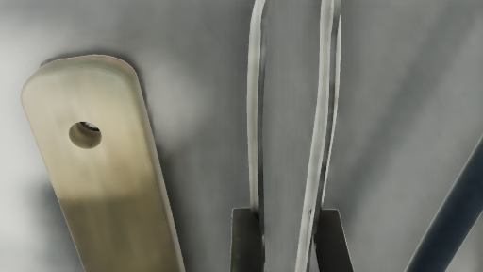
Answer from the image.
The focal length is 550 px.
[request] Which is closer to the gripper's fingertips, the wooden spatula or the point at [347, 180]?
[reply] point at [347, 180]
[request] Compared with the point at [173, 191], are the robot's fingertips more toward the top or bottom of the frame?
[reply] bottom
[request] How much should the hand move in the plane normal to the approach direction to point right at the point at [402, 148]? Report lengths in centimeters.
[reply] 3.3 right and 1.5 up
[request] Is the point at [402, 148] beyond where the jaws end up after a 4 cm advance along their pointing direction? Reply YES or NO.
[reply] NO
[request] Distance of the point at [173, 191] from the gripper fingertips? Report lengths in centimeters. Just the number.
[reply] 3.5
